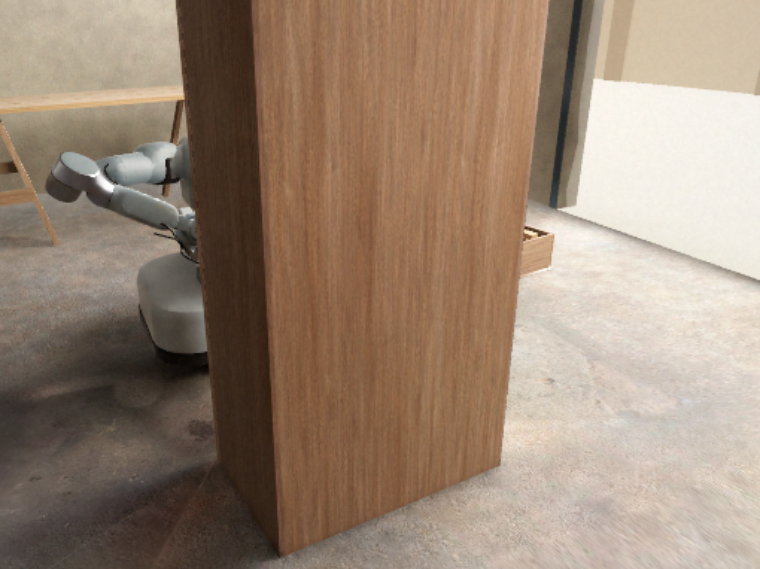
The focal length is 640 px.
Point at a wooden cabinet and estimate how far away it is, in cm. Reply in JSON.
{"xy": [347, 326], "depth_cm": 132.5}
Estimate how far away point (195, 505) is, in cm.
161.0
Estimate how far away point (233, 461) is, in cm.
163.9
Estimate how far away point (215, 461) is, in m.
1.773
